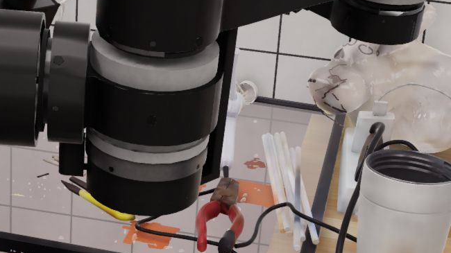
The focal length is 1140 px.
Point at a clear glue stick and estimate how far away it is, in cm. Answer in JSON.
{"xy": [270, 175], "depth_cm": 138.3}
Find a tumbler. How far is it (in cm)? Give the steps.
Location: (396, 203)
Opposite edges: (357, 227), (448, 232)
Span in pixels = sqrt((448 - 357)**2 + (232 - 227)**2) = 91 px
Real span ~ 8.7 cm
Distance = focal length * real span / span in pixels = 1140 * 8.7 / 91 = 109.0 cm
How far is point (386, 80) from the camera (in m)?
1.48
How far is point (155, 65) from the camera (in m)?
0.75
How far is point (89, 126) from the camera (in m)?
0.78
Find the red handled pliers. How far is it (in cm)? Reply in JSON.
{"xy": [227, 196], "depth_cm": 127.8}
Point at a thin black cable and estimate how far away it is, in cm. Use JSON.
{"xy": [297, 213], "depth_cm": 123.5}
